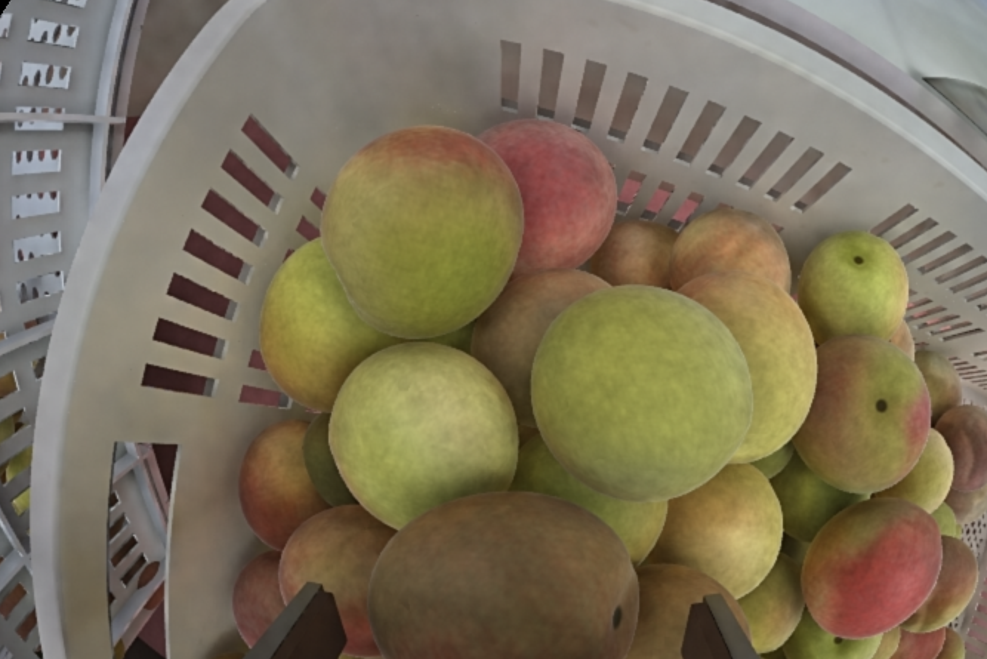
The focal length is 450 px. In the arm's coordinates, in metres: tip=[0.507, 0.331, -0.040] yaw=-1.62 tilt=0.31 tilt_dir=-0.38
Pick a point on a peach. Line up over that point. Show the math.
Peach: at (434, 193)
Spot straight below the gripper: (506, 573)
Offset right in the picture ≈ -0.017 m
Offset up in the picture ≈ 0.091 m
Picture right, in the arm's axes = (cos(yaw), sin(yaw)) = (cos(-1.62), sin(-1.62)) = (-0.049, -0.999)
Picture up, in the arm's axes = (-sin(yaw), cos(yaw)) = (0.999, -0.049)
Move = offset right * picture right + offset up * picture up = -0.017 * (-0.049, -0.999) + 0.091 * (0.999, -0.049) = (0.092, 0.013) m
New position = tip + move = (0.507, 0.331) + (0.092, 0.013) = (0.599, 0.344) m
Length of the move = sqrt(0.092^2 + 0.013^2) = 0.093 m
Lined up already (within 0.02 m)? 0.093 >= 0.02, so no
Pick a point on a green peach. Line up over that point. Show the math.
Green peach: at (679, 399)
Spot straight below the gripper: (506, 573)
Offset right in the picture ≈ 0.035 m
Offset up in the picture ≈ 0.048 m
Picture right, in the arm's axes = (cos(yaw), sin(yaw)) = (cos(-1.62), sin(-1.62)) = (-0.049, -0.999)
Picture up, in the arm's axes = (-sin(yaw), cos(yaw)) = (0.999, -0.049)
Move = offset right * picture right + offset up * picture up = 0.035 * (-0.049, -0.999) + 0.048 * (0.999, -0.049) = (0.046, -0.037) m
New position = tip + move = (0.507, 0.331) + (0.046, -0.037) = (0.553, 0.294) m
Length of the move = sqrt(0.046^2 + (-0.037)^2) = 0.059 m
Lined up already (within 0.02 m)? 0.059 >= 0.02, so no
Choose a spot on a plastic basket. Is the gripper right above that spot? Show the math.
Plastic basket: at (423, 45)
Spot straight below the gripper: (506, 573)
Offset right in the picture ≈ -0.031 m
Offset up in the picture ≈ 0.163 m
Picture right, in the arm's axes = (cos(yaw), sin(yaw)) = (cos(-1.62), sin(-1.62)) = (-0.049, -0.999)
Picture up, in the arm's axes = (-sin(yaw), cos(yaw)) = (0.999, -0.049)
Move = offset right * picture right + offset up * picture up = -0.031 * (-0.049, -0.999) + 0.163 * (0.999, -0.049) = (0.164, 0.023) m
New position = tip + move = (0.507, 0.331) + (0.164, 0.023) = (0.671, 0.354) m
Length of the move = sqrt(0.164^2 + 0.023^2) = 0.166 m
Lined up (within 0.02 m)? 0.166 >= 0.02, so no
